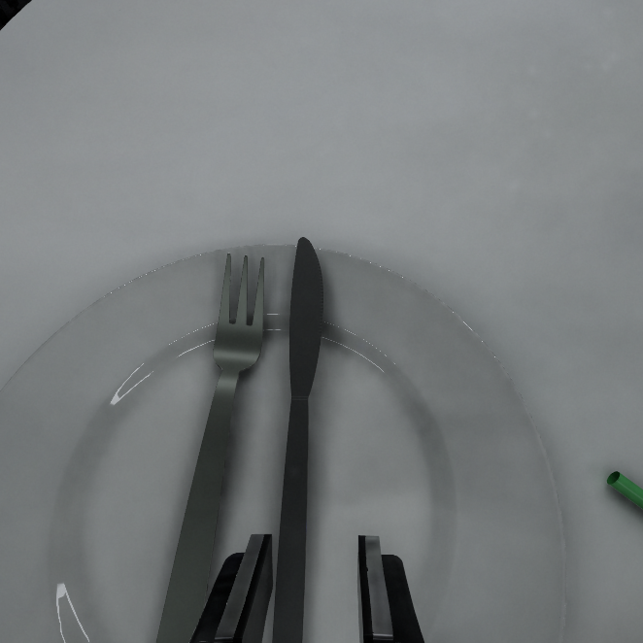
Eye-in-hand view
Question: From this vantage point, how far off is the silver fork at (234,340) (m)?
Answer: The silver fork at (234,340) sits about 0.194 meters away.

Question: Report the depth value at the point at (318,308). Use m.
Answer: I'd say 0.186 meters.

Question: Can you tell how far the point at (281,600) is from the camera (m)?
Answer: Roughly 0.138 meters from the viewpoint.

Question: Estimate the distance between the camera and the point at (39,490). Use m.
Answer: I'd estimate 0.158 meters.

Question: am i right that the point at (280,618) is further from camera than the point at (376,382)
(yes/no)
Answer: no

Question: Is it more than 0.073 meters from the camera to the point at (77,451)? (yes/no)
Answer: yes

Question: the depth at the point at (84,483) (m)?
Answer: Maybe 0.167 meters.

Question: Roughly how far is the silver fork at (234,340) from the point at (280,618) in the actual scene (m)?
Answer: I'd say 0.125 meters.

